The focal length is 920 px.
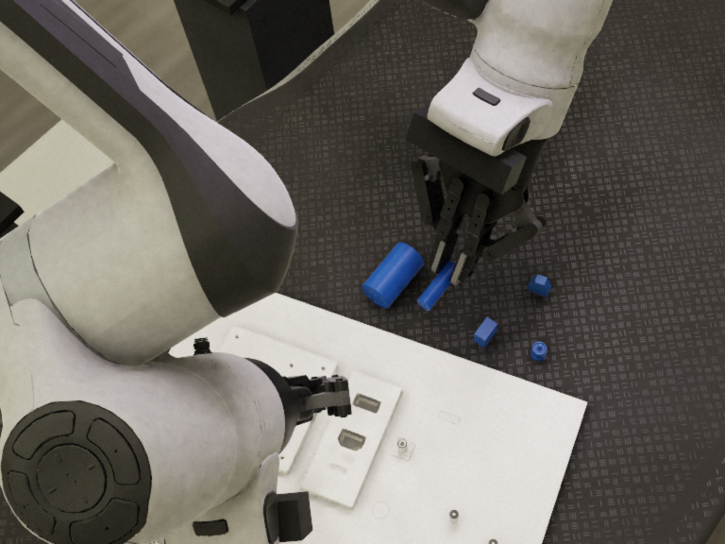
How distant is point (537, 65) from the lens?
0.68 meters

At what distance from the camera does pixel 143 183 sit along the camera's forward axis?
433 mm

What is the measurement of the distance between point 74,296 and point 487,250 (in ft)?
1.43

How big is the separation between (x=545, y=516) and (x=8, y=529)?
47.0 cm

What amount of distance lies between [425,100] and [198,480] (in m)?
0.65

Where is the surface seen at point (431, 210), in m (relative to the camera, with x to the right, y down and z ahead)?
(0.062, -0.055, 0.824)

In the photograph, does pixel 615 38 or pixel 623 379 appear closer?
pixel 623 379

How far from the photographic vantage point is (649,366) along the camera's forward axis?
33.41 inches

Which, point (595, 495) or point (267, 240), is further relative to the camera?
point (595, 495)

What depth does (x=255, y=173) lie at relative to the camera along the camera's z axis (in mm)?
457

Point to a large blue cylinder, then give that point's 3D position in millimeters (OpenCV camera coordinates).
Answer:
(389, 279), at (26, 7, 876)

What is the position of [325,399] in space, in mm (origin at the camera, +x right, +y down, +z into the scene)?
(-26, 88, 640)

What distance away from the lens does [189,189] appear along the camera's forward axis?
43.1cm

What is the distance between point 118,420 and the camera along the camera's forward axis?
0.41m

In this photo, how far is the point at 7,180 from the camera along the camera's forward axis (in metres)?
1.65

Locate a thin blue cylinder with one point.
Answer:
(443,281)

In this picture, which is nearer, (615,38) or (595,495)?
(595,495)

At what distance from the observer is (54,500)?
1.358 ft

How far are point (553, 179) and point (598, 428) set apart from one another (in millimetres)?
269
